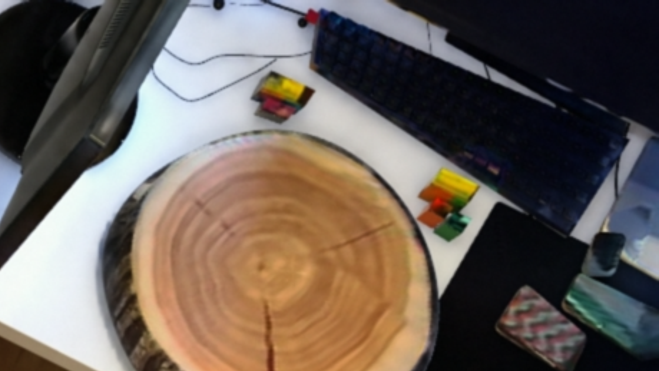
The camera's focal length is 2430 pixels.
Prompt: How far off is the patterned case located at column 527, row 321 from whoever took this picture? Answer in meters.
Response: About 2.81 m from the camera.

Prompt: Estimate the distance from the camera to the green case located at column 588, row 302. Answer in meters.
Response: Somewhere near 2.86 m.

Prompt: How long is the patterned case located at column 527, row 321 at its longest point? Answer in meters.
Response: It's 0.11 m long.

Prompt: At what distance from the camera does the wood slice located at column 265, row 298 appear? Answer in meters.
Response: 2.61 m, roughly.

